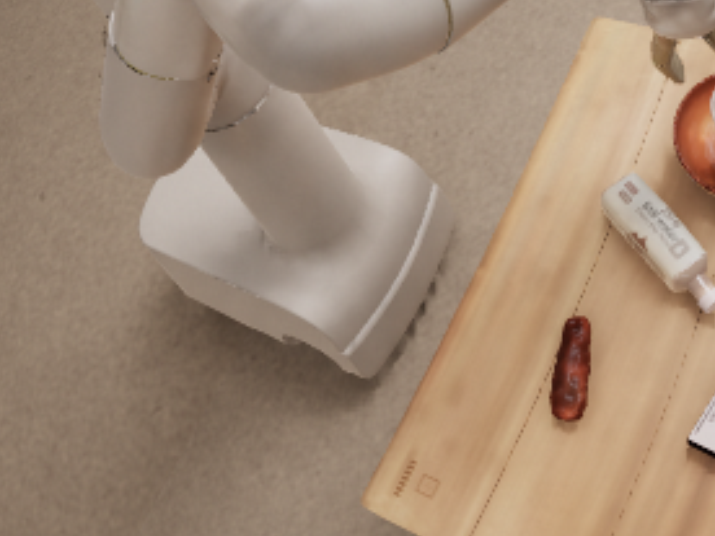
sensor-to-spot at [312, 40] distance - 51.0 cm
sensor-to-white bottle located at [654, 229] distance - 97.3 cm
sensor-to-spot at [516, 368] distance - 102.0 cm
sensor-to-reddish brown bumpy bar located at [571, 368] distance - 96.3 cm
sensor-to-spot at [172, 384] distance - 173.0 cm
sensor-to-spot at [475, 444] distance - 99.9 cm
